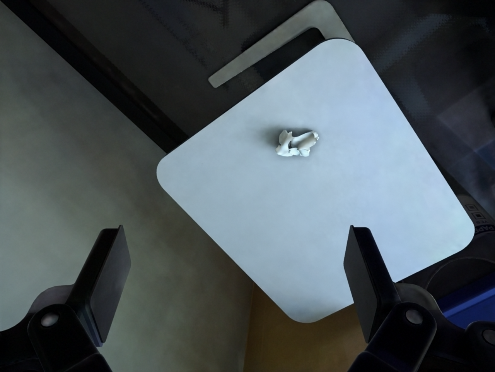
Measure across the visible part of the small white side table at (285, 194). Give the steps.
True size ~ 35.3 cm
Edge pixels: (216, 243), (403, 114)
Apparent size = sqrt((403 - 216)**2 + (243 - 114)**2) = 227 px
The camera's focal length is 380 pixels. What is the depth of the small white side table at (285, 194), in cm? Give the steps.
Depth = focal length * true size / apparent size = 380 * 35.3 / 227 = 59.1 cm
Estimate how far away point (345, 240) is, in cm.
61.5
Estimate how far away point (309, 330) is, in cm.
78.1
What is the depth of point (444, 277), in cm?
72.5
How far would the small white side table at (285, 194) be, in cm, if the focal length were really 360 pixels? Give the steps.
Depth = focal length * true size / apparent size = 360 * 35.3 / 227 = 56.0 cm
